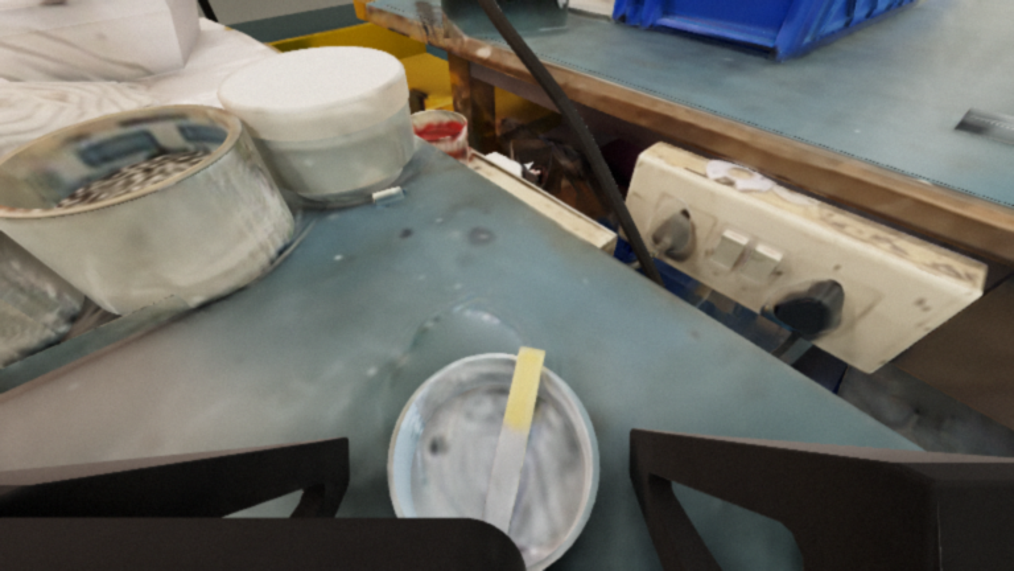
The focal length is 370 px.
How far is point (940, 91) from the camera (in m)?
0.31
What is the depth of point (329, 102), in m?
0.16
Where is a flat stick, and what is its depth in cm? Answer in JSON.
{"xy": [522, 380], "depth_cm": 10.8}
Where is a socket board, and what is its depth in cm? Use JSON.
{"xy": [841, 258], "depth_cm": 24.1}
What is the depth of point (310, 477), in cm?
8.9
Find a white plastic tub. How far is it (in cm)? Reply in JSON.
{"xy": [363, 176], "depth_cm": 19.2}
